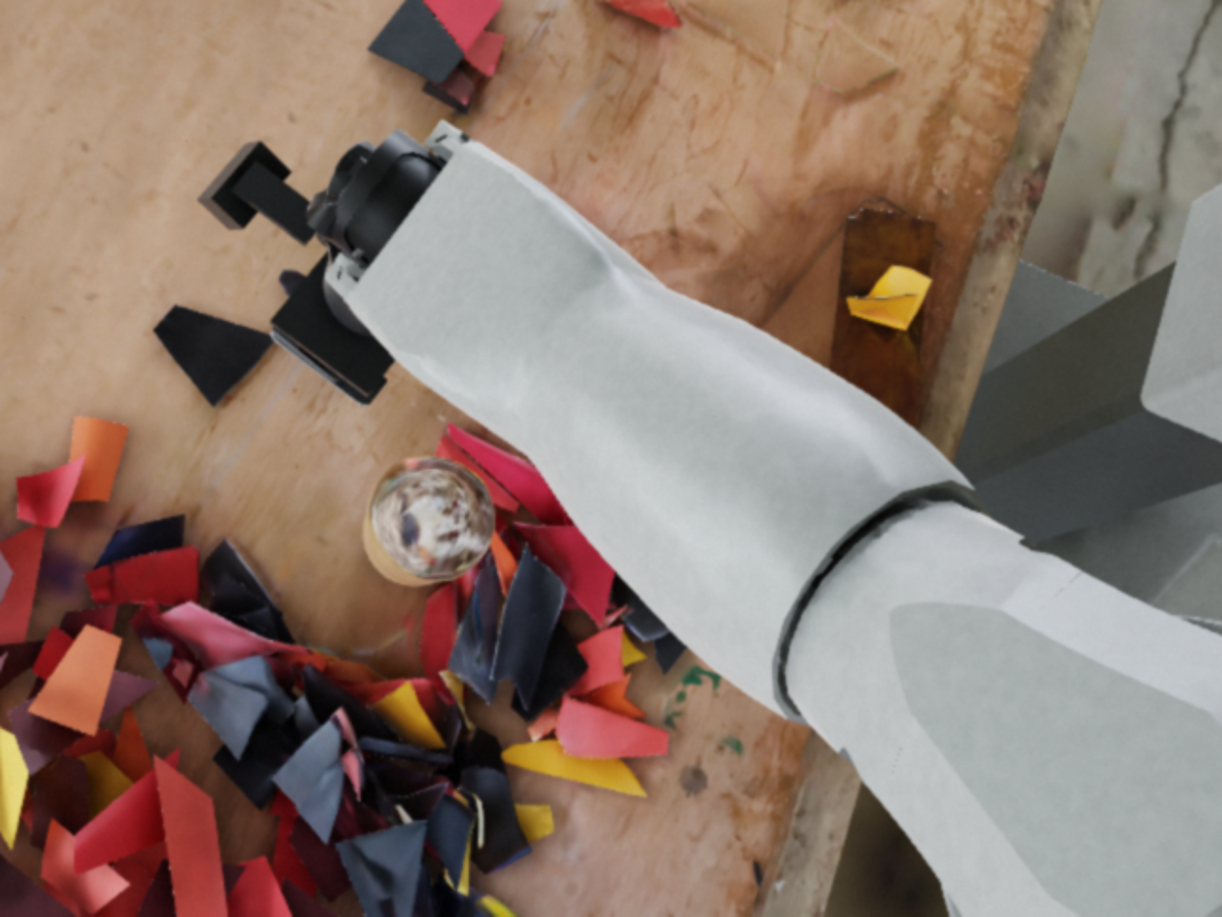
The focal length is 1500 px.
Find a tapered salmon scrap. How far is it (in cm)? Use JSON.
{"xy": [592, 735], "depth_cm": 88.3}
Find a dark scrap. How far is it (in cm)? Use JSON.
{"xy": [481, 655], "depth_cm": 87.2}
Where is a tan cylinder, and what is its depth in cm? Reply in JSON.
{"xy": [448, 507], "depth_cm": 78.7}
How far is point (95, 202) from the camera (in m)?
0.93
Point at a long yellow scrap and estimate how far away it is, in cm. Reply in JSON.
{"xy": [615, 775], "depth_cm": 88.2}
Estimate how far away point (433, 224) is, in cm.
62.3
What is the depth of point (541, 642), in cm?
88.8
